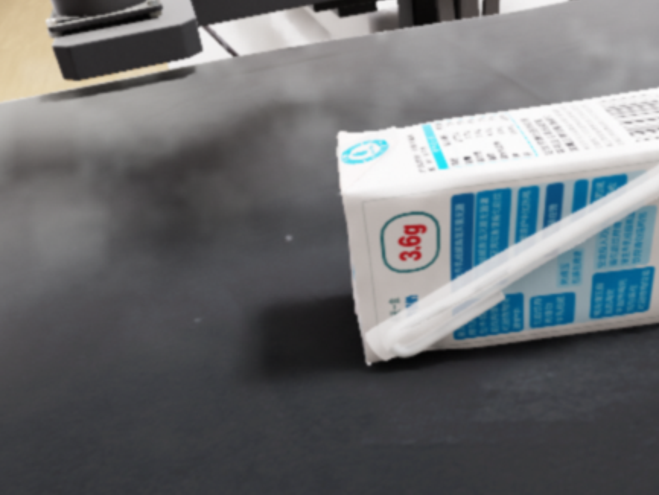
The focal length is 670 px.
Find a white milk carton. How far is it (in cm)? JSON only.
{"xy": [483, 213], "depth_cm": 18.9}
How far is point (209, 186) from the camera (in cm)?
33.5
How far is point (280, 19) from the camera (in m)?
1.039
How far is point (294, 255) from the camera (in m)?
0.274
